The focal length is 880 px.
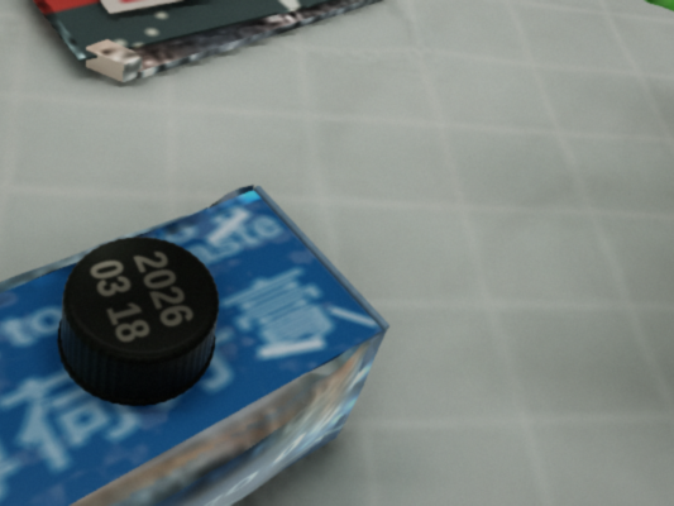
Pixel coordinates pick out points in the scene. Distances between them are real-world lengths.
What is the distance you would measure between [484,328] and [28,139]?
149mm

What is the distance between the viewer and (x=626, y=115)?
344 millimetres

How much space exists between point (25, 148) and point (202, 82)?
0.065 metres

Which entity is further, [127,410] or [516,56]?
[516,56]

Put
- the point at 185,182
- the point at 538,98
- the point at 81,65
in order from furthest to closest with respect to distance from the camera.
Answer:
the point at 538,98 → the point at 81,65 → the point at 185,182

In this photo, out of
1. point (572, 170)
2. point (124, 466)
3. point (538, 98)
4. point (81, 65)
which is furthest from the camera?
point (538, 98)

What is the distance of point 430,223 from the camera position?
28.4 centimetres

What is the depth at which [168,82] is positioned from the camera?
29.8cm

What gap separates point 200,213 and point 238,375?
4.3cm

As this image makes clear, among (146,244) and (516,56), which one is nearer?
(146,244)

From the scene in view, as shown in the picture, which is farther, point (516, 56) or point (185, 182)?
point (516, 56)

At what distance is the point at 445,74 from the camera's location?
13.10 inches

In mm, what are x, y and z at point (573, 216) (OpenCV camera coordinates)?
(80, -12, 300)

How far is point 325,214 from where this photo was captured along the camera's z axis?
0.276 metres

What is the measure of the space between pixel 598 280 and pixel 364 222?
78 millimetres

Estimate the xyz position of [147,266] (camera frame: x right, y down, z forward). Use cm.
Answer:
(-3.6, 0.3, 16.7)

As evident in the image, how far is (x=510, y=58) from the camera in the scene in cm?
35.0

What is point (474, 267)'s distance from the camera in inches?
10.87

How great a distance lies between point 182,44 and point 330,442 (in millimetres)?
152

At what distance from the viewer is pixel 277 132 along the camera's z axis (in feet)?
0.963

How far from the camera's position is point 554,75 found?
0.350 m

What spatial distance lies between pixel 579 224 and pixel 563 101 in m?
0.064

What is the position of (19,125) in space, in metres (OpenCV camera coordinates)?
(-0.098, -0.039, 0.271)
